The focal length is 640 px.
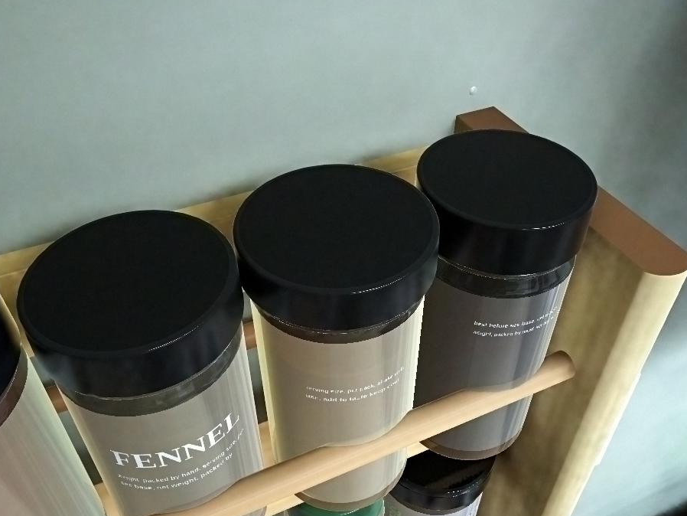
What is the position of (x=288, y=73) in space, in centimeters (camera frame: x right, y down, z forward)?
(-1.7, -5.5, 18.9)

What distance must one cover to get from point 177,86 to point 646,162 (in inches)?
8.59

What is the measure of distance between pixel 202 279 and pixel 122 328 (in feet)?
0.065

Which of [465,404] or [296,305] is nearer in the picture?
[296,305]

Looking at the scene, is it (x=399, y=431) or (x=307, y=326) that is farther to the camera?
(x=399, y=431)

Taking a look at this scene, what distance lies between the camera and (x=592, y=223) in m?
0.181

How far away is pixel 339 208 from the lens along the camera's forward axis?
16.0cm

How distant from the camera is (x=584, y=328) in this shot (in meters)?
0.195

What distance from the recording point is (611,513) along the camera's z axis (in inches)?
24.50

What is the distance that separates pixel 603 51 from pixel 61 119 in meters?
0.190

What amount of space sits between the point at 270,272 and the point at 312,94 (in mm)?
76

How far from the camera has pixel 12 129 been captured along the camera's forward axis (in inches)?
6.52

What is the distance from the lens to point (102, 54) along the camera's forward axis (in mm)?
164

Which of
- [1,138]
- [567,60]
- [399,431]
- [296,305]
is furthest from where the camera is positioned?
[567,60]

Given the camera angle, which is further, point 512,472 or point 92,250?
point 512,472

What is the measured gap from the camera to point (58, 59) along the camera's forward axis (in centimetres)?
16.0

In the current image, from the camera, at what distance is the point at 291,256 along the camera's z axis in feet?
0.482

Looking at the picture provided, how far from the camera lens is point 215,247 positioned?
148mm

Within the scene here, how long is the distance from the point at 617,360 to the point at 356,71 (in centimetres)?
11.7

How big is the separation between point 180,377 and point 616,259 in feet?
0.387

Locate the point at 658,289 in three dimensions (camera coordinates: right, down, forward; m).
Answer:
(0.082, 0.008, 0.168)

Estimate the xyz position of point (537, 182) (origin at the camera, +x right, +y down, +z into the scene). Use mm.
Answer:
(51, -20, 167)

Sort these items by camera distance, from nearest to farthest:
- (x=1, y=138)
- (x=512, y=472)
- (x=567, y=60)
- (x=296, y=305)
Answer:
(x=296, y=305) → (x=1, y=138) → (x=567, y=60) → (x=512, y=472)
